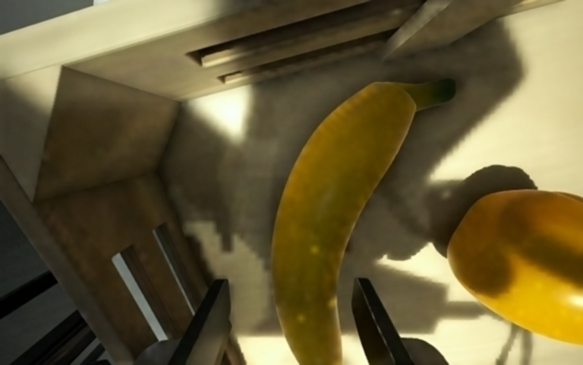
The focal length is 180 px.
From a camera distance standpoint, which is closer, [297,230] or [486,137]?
[297,230]

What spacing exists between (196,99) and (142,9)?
0.05 metres

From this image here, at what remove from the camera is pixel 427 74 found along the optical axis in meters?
0.08

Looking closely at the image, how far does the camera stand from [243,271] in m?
0.11

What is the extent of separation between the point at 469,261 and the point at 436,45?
0.10 meters

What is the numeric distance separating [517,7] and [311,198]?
11.3 centimetres

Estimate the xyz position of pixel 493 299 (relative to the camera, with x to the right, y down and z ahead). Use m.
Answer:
(0.083, 0.048, 0.072)

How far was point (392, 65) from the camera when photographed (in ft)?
0.27

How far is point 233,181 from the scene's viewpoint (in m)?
0.10

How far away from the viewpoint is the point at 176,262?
10.2 centimetres

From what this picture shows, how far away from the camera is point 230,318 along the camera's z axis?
0.12 metres

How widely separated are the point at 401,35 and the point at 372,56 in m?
0.02

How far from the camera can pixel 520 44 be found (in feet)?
0.26

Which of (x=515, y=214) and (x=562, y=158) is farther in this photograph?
(x=562, y=158)

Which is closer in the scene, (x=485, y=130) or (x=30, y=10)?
(x=485, y=130)

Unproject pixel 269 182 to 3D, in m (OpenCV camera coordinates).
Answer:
(-0.012, 0.000, 0.098)

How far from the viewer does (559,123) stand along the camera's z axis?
0.291 feet
